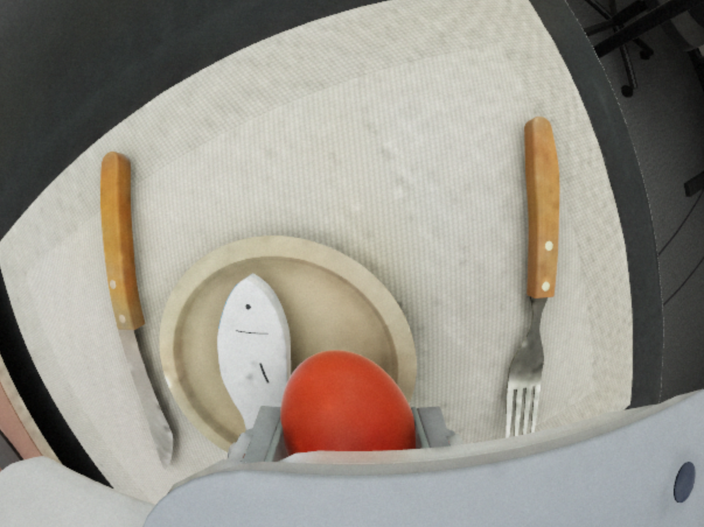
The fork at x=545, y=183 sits thirteen centimetres from the camera.
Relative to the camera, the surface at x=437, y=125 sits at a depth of fourteen centimetres.
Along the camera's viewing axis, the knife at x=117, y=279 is thirteen centimetres out.
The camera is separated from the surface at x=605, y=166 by fourteen centimetres.
